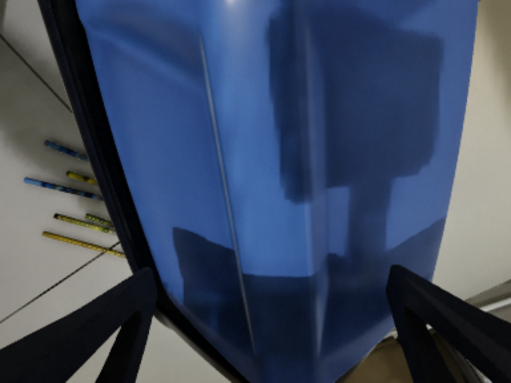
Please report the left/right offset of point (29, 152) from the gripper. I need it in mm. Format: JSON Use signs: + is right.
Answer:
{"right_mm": -306}
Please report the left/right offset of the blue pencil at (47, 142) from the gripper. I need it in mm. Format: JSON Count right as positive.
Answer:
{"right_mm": -275}
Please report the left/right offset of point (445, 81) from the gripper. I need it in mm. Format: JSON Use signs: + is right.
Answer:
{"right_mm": 62}
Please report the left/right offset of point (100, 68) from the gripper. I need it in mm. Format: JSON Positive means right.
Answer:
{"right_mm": -69}
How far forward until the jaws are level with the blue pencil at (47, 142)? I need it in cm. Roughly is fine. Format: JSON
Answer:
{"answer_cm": 28}
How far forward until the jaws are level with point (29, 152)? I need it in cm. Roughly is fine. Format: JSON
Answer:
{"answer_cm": 28}
